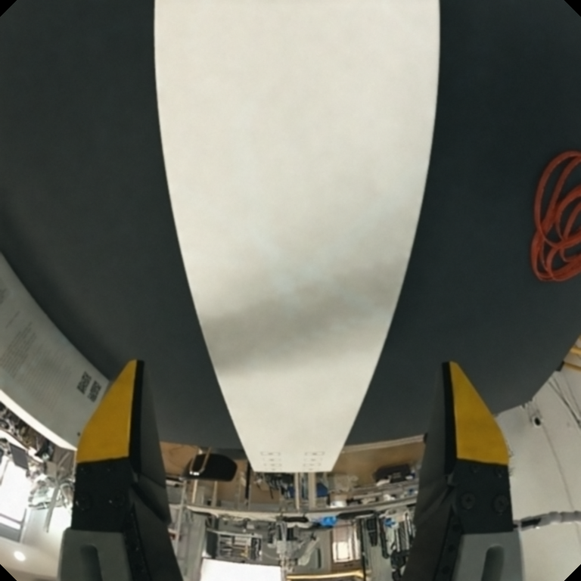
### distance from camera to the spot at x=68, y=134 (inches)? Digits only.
5

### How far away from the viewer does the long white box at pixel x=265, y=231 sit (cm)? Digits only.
6

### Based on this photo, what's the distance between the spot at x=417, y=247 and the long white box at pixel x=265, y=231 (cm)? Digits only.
16

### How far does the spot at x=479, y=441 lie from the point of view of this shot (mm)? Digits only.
59

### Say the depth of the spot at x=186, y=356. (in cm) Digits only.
27

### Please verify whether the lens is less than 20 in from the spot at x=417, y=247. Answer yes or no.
yes

